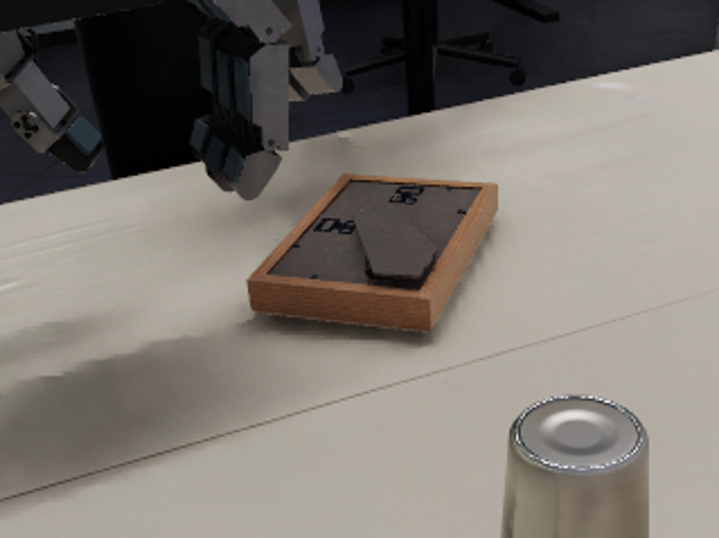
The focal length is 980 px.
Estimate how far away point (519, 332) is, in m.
0.591
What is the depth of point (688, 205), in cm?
71.4
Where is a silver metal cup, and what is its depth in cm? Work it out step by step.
Position in the image: (598, 449)
Edges: (500, 530), (648, 530)
Size in pixels = 648 − 500 = 148 px
Real size ≈ 5.1 cm
Distance from the camera = focal length × real size ÷ size in pixels = 980 × 5.1 ÷ 148 = 33.8 cm
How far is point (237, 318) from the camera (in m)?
0.631
